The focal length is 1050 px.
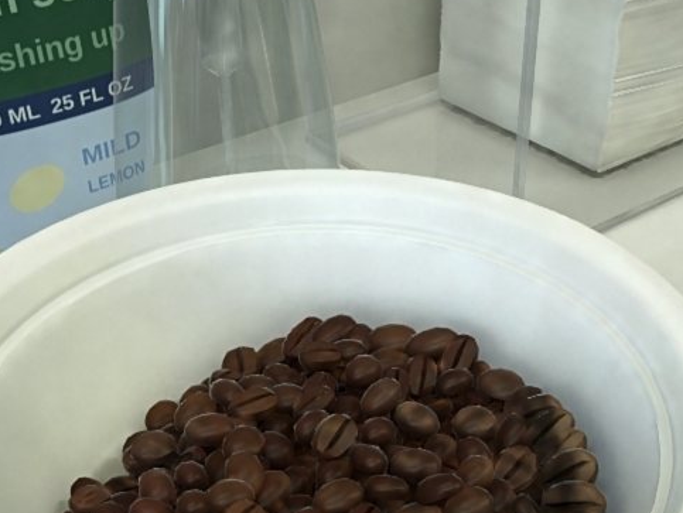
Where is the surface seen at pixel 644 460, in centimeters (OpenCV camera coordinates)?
(5.7, 3.8, 19.4)

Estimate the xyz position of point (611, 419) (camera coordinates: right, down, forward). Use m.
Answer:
(0.056, 0.033, 0.212)

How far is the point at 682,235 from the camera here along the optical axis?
34.0 cm

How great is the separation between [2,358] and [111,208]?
0.046 metres

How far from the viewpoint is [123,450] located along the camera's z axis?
0.778 ft

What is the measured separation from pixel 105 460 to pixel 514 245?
104mm

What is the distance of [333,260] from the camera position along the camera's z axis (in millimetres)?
256

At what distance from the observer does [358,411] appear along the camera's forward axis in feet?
0.749

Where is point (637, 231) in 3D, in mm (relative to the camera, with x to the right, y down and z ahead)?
(97, -8, 343)

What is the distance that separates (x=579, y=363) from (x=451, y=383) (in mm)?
28

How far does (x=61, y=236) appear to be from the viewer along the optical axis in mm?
235

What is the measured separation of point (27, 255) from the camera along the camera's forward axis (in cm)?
22.8

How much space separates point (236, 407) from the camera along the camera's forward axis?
9.01 inches

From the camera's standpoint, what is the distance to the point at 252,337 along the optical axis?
10.15 inches

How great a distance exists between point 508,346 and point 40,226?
5.57 inches

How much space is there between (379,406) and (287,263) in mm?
49

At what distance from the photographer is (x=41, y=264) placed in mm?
229
